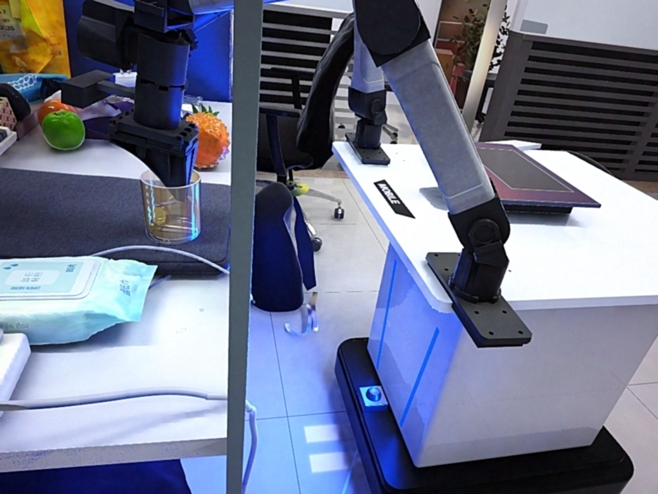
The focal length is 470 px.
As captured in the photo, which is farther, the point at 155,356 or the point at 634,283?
the point at 634,283

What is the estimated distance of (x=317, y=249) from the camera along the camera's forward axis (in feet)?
7.087

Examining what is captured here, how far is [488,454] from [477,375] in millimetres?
295

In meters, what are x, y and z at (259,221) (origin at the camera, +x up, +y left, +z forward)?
(0.085, 0.232, 1.568)

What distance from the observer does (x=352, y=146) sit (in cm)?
117.2

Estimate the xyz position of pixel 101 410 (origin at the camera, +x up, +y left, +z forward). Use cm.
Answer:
(-15.1, 21.0, 43.2)

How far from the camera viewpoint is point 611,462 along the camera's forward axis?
46.52 inches

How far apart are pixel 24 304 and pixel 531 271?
0.683 meters

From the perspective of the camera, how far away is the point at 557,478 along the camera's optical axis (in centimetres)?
113.6

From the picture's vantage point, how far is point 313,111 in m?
1.891

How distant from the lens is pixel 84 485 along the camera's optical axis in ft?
2.200

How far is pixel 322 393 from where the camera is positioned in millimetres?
1443

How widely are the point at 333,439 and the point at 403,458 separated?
10.14 inches

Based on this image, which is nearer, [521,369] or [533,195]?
[533,195]

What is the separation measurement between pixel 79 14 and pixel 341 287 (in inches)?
50.27

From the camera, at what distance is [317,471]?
47.77 inches

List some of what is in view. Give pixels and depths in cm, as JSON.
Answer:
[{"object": "clear cup", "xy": [169, 225], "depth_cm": 63.4}, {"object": "green apple", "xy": [60, 123], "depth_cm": 91.8}]

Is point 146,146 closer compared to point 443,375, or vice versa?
point 146,146
